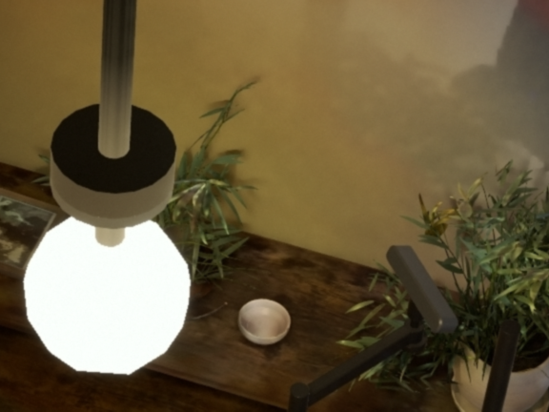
The z-distance from the camera to the small white bowl near column 258, row 319 is 4.6 metres.
Looking through the camera, the small potted plant near column 189, row 234 is about 4.6 metres away.
The photo places the green potted plant near column 477, row 340 at a depth of 4.3 metres.
The distance between the lens and the surface at column 496, row 278 is 4.3 metres.
The surface at column 473, row 39 appears at a camera distance of 4.3 metres.
As far as I can tell, the surface at column 449, row 326 is 3.9 metres from the camera.
The photo places the surface at column 467, row 160 at a depth of 4.5 metres.
